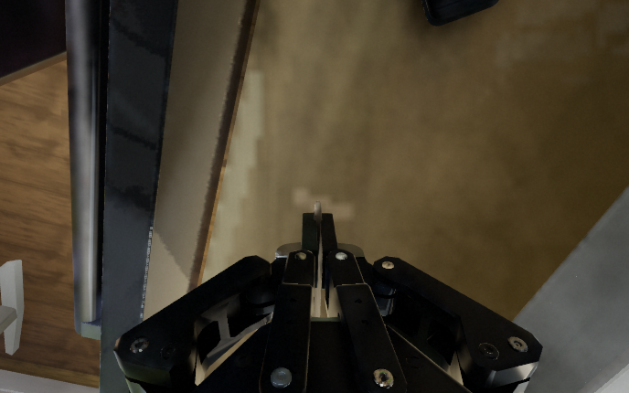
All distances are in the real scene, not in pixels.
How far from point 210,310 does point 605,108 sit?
290 mm

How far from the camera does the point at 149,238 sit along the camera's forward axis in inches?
5.11

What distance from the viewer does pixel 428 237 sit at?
283 mm

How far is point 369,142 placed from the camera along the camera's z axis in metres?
0.24

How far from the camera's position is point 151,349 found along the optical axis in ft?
0.30

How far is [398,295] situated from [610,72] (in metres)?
0.22

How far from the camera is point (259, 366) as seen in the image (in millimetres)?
91

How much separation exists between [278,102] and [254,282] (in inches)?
5.77

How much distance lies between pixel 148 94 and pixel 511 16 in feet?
0.72

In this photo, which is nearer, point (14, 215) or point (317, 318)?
point (317, 318)

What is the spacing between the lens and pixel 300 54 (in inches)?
8.54

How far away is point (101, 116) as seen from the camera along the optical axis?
13.9 cm

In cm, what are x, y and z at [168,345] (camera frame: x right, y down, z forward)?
(-4.3, 4.3, 9.2)

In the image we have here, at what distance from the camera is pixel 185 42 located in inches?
4.30

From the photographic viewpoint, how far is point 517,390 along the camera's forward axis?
0.10 metres

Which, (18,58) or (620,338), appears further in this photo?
(18,58)

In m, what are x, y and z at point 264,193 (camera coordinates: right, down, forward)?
(-0.041, -0.002, 0.261)

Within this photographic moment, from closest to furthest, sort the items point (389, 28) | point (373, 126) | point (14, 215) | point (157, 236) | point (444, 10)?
point (157, 236), point (444, 10), point (389, 28), point (373, 126), point (14, 215)

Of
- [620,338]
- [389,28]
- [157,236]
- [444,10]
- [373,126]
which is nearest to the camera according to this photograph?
[620,338]

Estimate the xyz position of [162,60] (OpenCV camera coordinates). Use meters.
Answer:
(-0.047, -0.042, 0.101)

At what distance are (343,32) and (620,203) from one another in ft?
0.55

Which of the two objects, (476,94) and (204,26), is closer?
(204,26)
